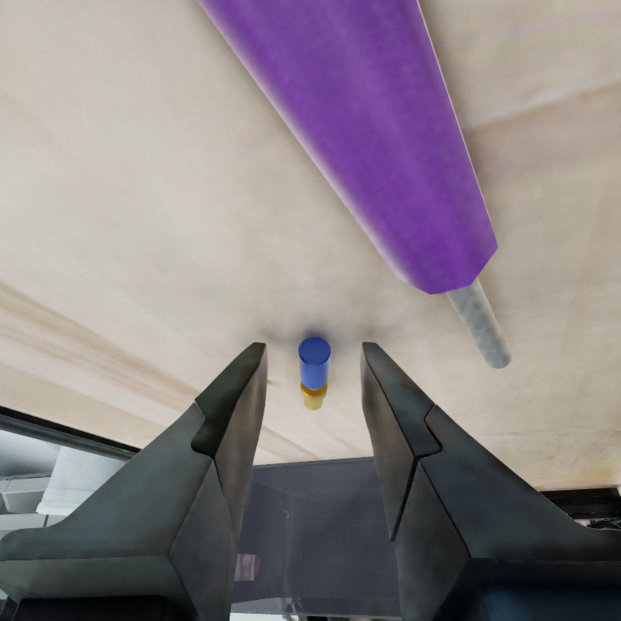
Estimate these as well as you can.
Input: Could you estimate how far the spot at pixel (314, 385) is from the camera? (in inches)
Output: Approximately 5.4 in.
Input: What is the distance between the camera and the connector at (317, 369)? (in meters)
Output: Approximately 0.126 m.
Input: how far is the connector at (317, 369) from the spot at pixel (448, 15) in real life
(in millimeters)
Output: Approximately 92 mm.
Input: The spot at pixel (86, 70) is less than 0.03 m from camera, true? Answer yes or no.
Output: No.
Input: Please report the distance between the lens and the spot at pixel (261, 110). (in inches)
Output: Approximately 2.5 in.
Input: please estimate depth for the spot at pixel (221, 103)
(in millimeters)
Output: Approximately 64 mm.
